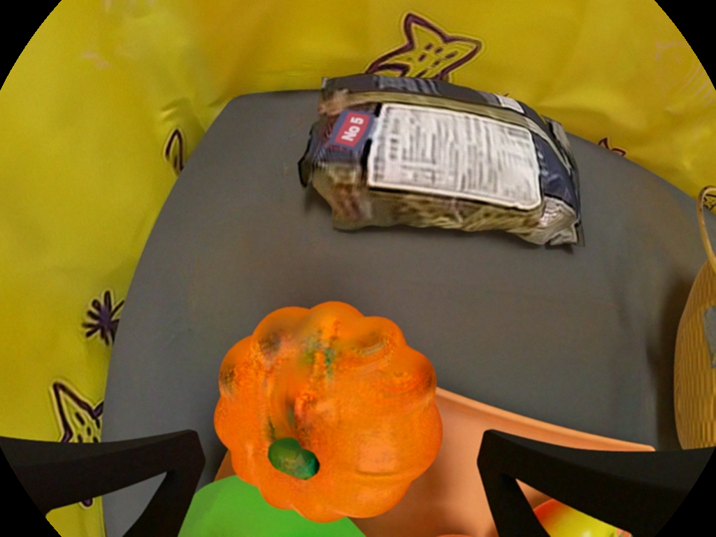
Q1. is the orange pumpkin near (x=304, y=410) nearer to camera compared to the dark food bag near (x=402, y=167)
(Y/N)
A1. Y

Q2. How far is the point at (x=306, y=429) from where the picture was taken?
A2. Around 6.7 centimeters

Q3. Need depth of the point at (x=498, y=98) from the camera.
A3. Around 15.9 centimeters

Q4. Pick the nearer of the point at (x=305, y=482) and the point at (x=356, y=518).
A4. The point at (x=305, y=482)

